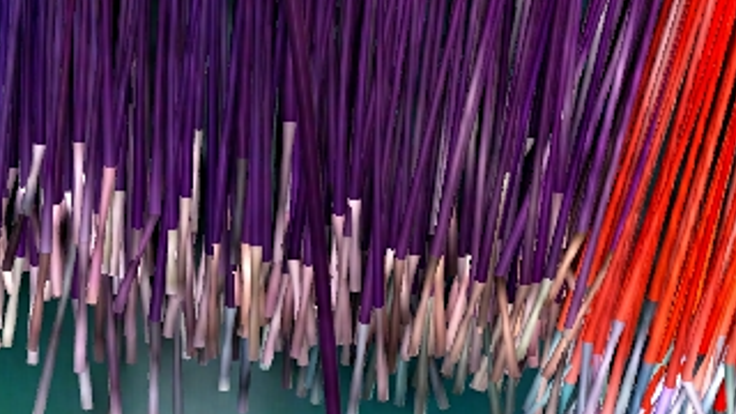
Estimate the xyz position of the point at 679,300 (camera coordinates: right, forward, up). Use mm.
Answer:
(38, 181, -11)

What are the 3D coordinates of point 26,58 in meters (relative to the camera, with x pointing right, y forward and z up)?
(-0.040, 0.171, 0.017)

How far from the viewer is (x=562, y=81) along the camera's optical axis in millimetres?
174

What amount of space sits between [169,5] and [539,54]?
0.044 meters

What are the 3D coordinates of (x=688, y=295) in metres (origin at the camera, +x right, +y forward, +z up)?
(0.039, 0.180, -0.011)

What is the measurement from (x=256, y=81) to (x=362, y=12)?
16mm

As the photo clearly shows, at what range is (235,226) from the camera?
0.574ft

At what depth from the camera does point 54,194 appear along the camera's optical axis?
0.566ft

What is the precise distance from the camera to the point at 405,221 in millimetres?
176

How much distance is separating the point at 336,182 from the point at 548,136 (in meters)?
0.028

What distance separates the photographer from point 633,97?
176 millimetres

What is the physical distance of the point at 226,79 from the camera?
0.567ft

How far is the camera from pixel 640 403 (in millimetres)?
183

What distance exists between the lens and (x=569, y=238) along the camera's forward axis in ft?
0.592

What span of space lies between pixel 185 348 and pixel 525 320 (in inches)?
1.65

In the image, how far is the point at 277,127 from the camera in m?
0.177
